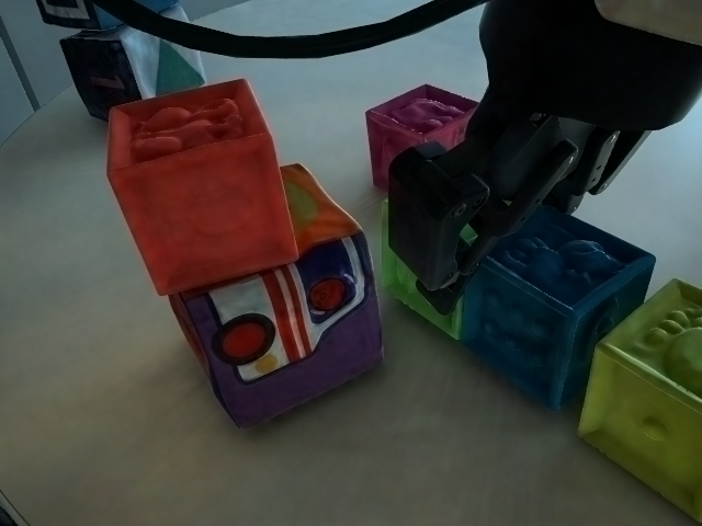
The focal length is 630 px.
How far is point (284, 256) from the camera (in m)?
0.241
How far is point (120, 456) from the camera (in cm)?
27.9
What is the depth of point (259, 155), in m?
0.215
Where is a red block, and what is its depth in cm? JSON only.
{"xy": [189, 175], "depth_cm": 21.5}
